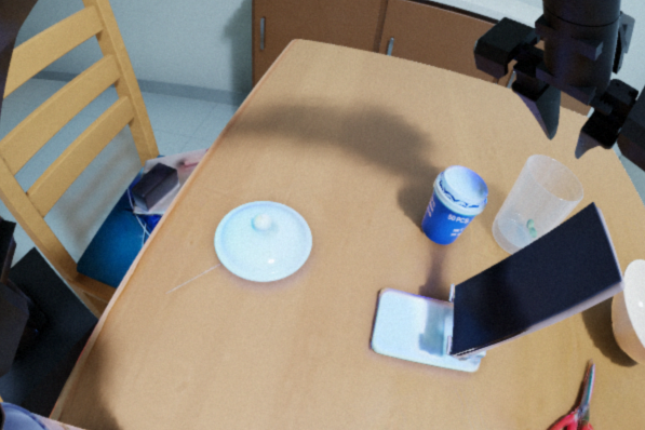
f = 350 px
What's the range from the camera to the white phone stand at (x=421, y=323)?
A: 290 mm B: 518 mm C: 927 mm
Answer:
A
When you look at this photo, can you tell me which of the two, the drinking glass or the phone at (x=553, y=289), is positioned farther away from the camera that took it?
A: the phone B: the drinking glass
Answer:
B
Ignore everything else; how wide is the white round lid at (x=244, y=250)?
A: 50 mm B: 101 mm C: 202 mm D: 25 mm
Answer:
B
